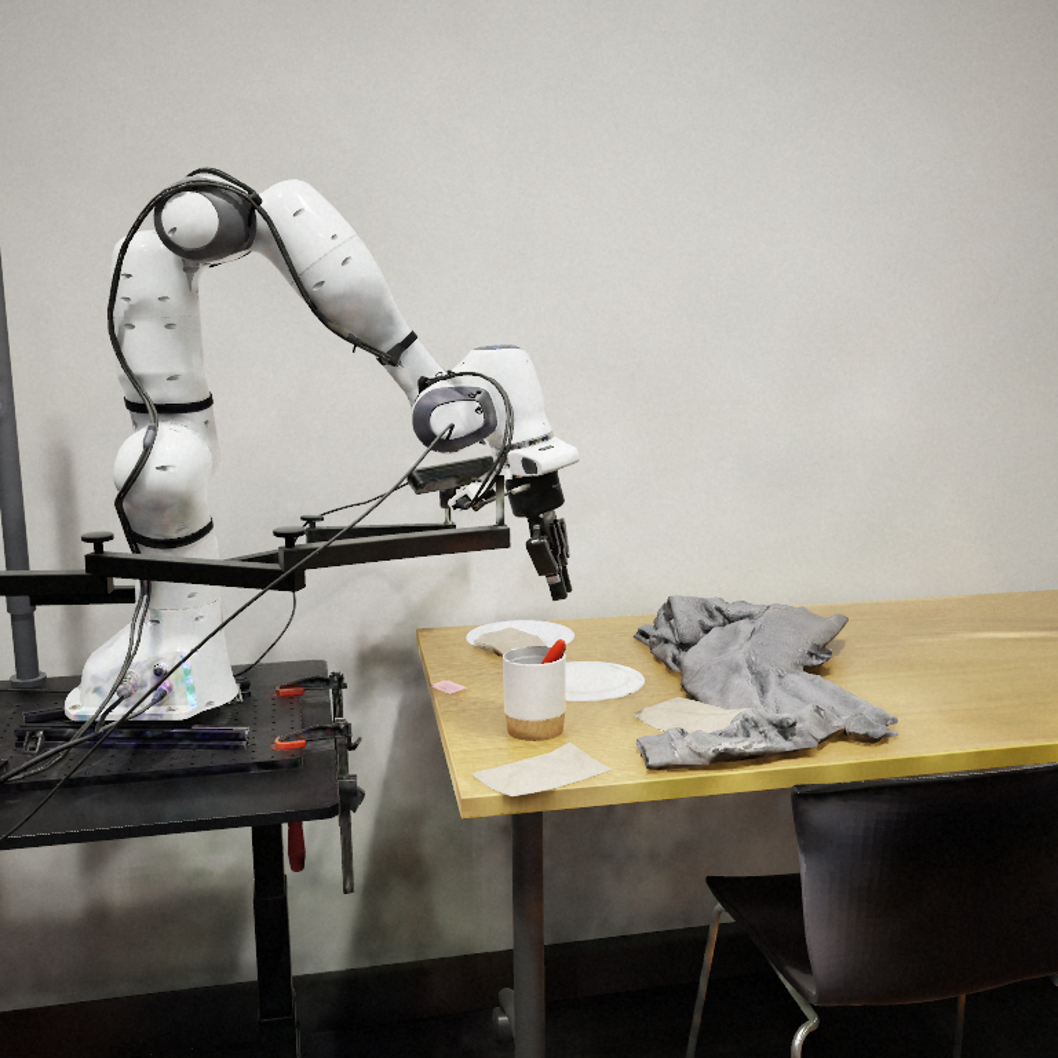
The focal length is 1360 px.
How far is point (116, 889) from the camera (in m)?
2.435
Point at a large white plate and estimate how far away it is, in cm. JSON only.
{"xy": [604, 682], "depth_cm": 213.2}
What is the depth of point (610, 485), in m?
2.519
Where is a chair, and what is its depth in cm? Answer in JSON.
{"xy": [988, 853], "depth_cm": 181.3}
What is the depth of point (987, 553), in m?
2.753
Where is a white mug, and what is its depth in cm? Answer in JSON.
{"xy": [544, 689], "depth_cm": 189.9}
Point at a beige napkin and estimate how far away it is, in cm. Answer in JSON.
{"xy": [569, 765], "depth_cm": 182.7}
